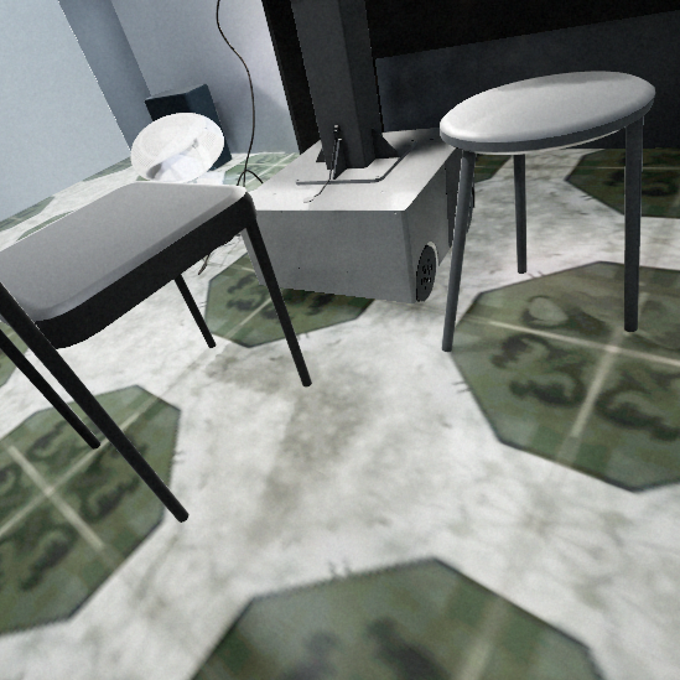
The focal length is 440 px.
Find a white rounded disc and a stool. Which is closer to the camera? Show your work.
White rounded disc: at (201, 143), depth ~ 206.2 cm
Stool: at (541, 120), depth ~ 69.0 cm
Compare the depths: 69.0 < 206.2
Answer: stool
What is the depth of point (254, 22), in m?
2.120
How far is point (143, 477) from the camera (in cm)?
75.3
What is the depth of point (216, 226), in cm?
70.3
